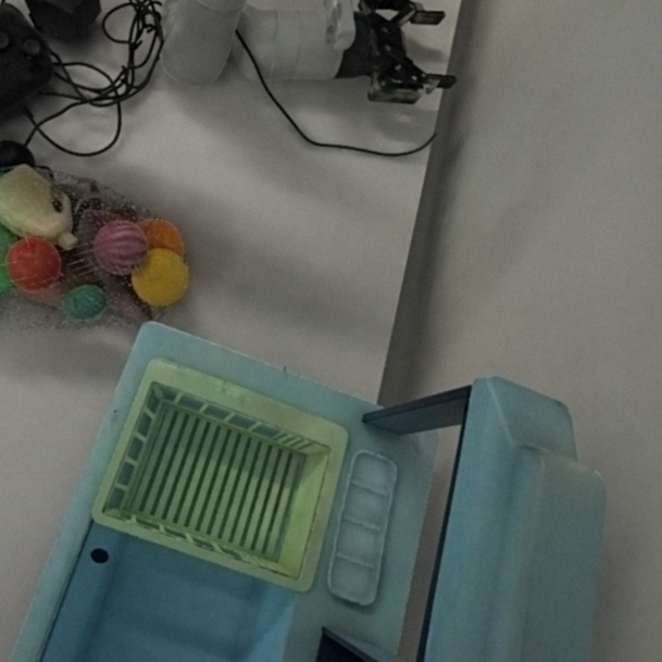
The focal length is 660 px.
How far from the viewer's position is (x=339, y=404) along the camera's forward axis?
585 mm

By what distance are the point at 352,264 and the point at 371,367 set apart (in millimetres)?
115

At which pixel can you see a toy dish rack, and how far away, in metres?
[307,502], 0.580 metres

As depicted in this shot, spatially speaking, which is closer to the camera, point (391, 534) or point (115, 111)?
point (391, 534)

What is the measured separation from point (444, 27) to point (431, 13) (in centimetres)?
7.4

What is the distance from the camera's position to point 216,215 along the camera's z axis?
0.701 m

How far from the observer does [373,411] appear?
0.568 m

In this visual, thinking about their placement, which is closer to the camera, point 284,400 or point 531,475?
point 531,475

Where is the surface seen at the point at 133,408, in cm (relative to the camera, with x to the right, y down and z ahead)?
(-15.9, 6.1, 52.8)

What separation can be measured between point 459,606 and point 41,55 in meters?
0.611

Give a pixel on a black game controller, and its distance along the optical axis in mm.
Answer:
(22, 61), 621 mm

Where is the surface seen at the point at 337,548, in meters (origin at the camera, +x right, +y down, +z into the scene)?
(0.003, 0.171, 0.557)

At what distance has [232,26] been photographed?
25.44 inches

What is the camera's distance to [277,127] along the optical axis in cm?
74.7

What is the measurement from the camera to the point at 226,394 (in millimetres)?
555

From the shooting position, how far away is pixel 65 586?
1.640 feet

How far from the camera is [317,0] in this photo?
2.640 feet

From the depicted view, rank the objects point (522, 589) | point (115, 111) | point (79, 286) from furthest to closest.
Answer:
point (115, 111), point (79, 286), point (522, 589)

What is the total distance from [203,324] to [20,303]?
180 millimetres
